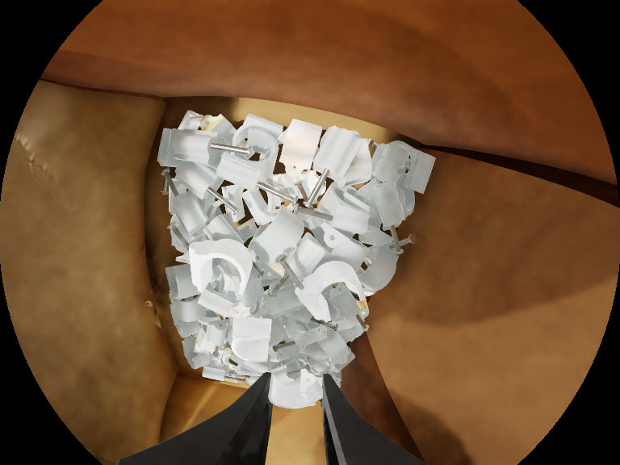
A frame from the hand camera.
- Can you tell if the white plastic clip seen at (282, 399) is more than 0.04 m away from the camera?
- Yep
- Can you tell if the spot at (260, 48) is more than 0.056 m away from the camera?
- Nope
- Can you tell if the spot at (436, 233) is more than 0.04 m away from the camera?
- Yep
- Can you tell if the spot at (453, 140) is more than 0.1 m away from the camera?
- Nope
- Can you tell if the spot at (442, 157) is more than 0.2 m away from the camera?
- Nope
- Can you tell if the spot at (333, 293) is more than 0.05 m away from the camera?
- Yep
